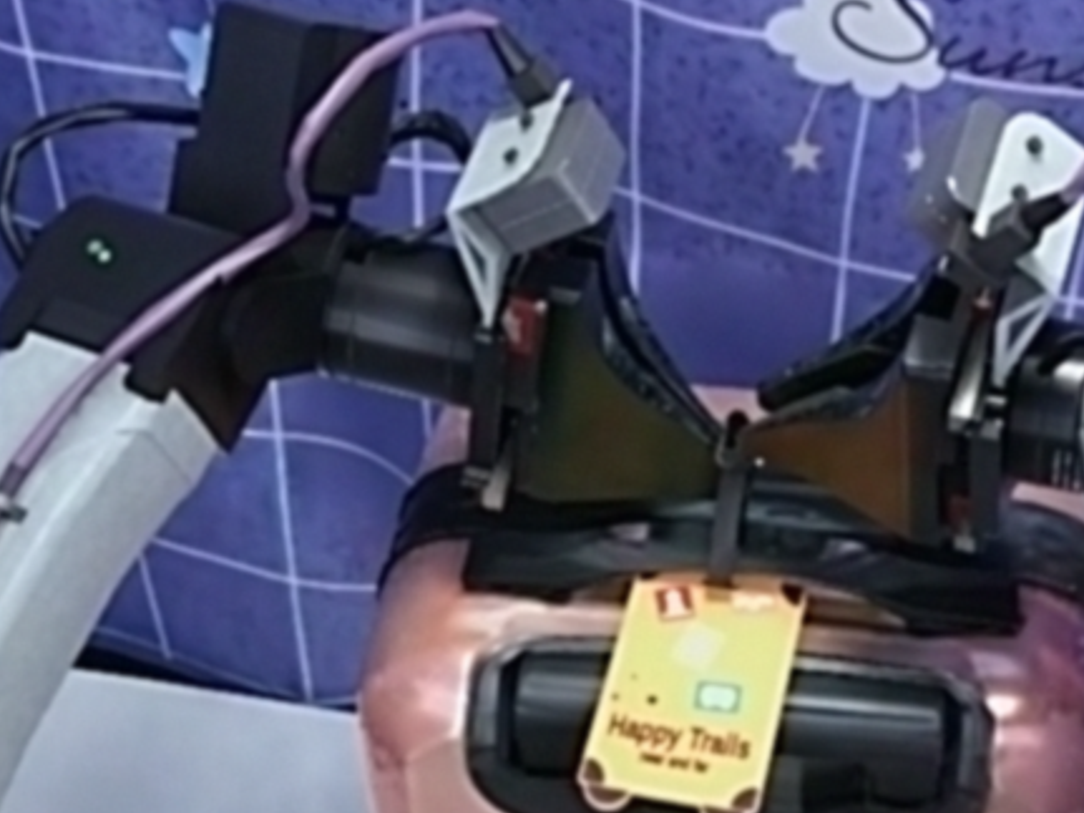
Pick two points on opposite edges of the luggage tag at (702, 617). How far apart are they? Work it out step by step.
True span ≈ 6.6 cm
Endpoints: (629, 599), (796, 641)
Span in the image = √((796 - 629)² + (641 - 599)²) = 172 px
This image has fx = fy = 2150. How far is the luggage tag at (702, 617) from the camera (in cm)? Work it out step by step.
Distance from the camera = focal length × true span / span in the image = 2150 × 6.6 / 172 = 82.5 cm
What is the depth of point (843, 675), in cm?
80.5
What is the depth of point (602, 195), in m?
0.700
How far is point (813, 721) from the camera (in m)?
0.795
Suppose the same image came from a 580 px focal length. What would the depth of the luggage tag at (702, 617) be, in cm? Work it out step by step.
Distance from the camera = focal length × true span / span in the image = 580 × 6.6 / 172 = 22.3 cm
